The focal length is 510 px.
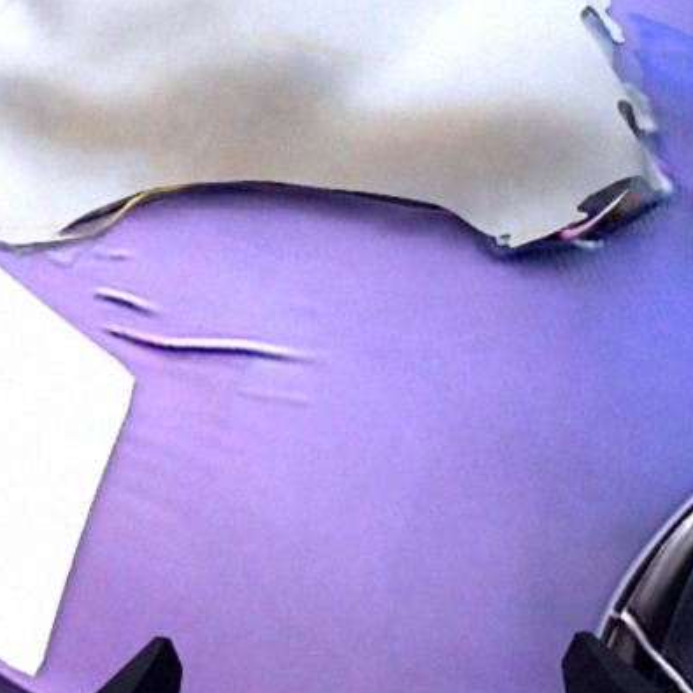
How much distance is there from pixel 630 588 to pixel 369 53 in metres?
0.366

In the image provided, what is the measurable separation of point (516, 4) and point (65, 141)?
34.9cm

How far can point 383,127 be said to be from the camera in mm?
288

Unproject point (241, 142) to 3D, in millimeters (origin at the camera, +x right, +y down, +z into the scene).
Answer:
(-66, -126, 298)

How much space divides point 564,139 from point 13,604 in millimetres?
452

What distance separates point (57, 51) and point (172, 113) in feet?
0.450

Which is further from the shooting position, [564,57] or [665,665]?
[564,57]

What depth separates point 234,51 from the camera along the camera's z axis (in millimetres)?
282

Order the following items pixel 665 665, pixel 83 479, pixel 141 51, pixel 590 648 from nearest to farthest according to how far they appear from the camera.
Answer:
pixel 590 648
pixel 665 665
pixel 83 479
pixel 141 51

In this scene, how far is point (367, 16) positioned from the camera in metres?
0.295

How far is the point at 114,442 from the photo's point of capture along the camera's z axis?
0.909 ft

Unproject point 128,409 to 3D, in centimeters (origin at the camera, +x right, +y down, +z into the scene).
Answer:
(-12.8, 3.9, 28.3)

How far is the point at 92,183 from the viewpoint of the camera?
0.311 m

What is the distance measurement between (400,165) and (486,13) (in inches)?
5.68

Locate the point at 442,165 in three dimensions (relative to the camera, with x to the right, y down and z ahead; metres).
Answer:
(0.057, -0.107, 0.287)

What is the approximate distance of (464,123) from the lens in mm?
279

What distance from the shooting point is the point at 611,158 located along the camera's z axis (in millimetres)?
283

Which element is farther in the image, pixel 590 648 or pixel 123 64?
pixel 123 64

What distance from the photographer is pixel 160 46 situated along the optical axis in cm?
29.5

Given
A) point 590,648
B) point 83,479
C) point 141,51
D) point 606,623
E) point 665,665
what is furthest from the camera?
point 141,51

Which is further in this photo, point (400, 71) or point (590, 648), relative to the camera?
point (400, 71)

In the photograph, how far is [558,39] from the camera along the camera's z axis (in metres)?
0.290

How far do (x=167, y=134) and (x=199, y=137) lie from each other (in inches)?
0.92
